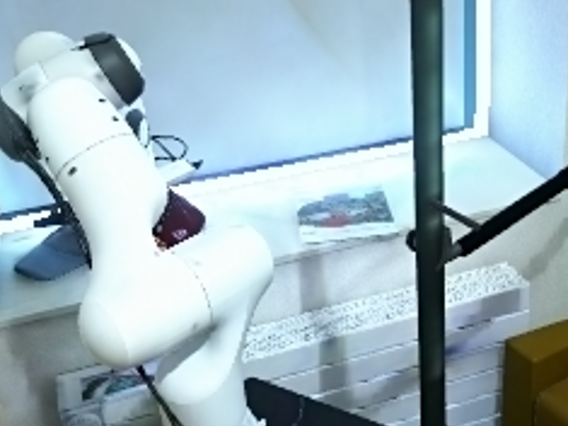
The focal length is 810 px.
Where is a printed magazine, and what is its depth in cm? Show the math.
Location: (363, 206)
Edges: (297, 217), (388, 206)
Apparent size = √((388 − 297)² + (217 − 206)²) = 92 px
Physical size ≈ 21.9 cm
Distance = focal length × physical size ÷ apparent size = 810 × 21.9 ÷ 92 = 192.8 cm
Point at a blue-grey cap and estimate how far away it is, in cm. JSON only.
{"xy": [64, 252], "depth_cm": 178.7}
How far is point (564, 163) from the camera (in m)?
1.917
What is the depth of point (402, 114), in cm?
215.5
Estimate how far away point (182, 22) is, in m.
1.878
